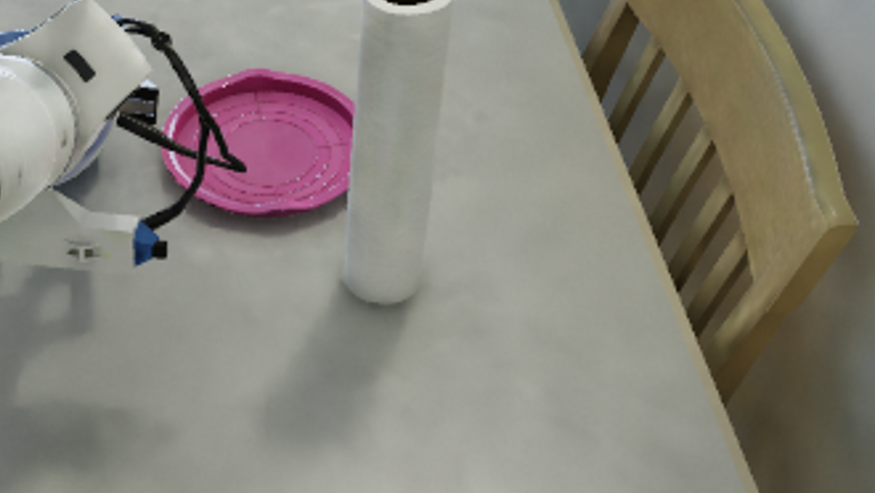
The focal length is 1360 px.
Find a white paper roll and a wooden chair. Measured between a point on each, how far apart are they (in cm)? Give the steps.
White paper roll: pixel (377, 173), depth ≈ 95.7 cm
Wooden chair: pixel (799, 239), depth ≈ 99.2 cm
Offset across the image ≈ 30.8 cm
Depth offset = 99.2 - 95.7 = 3.5 cm
Straight-line distance = sqrt(offset across the image^2 + depth offset^2) = sqrt(30.8^2 + 3.5^2) = 31.0 cm
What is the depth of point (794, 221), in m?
1.001
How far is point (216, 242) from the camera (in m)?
1.088
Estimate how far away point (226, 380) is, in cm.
99.4
